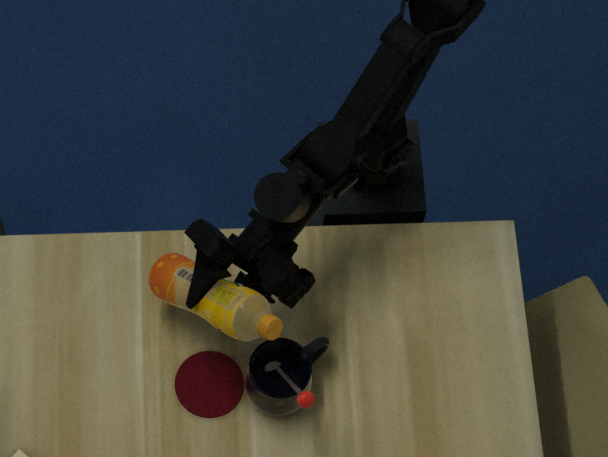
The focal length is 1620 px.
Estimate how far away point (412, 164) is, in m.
2.254
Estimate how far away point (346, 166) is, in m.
1.988
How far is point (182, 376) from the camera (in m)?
2.134
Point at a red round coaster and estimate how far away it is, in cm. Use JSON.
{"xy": [203, 391], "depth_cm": 212.6}
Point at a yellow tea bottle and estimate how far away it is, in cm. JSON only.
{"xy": [221, 306], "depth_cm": 199.5}
